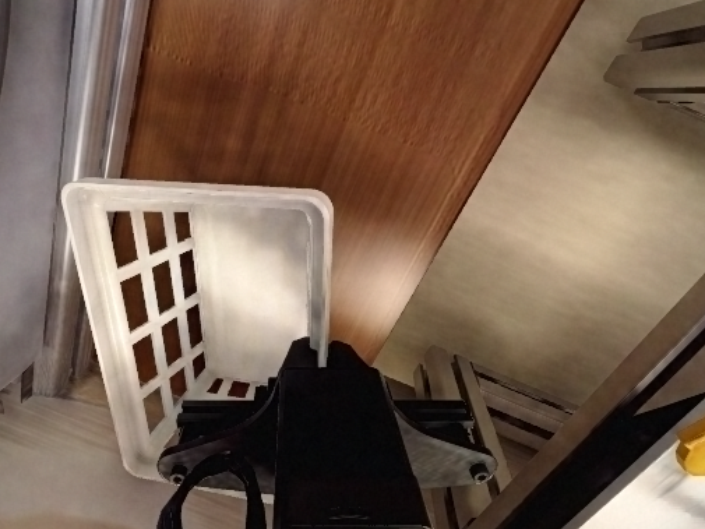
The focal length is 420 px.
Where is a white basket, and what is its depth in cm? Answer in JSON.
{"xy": [270, 288], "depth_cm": 22.3}
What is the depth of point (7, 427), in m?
0.237
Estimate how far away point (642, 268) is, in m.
0.335
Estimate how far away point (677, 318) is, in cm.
16.1
